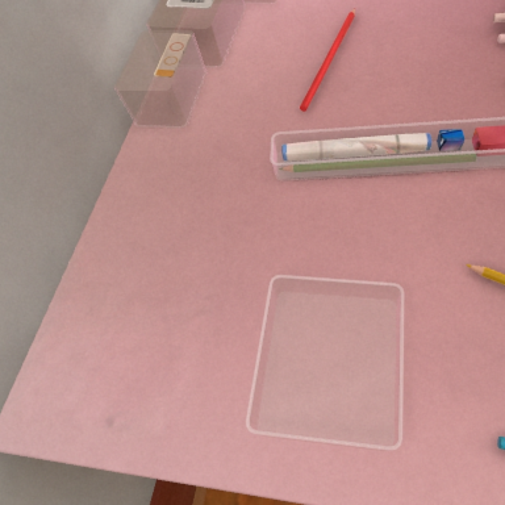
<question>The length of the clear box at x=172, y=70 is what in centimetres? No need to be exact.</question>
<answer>about 10 centimetres</answer>
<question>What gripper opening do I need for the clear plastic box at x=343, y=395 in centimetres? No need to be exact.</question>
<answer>about 10 centimetres</answer>
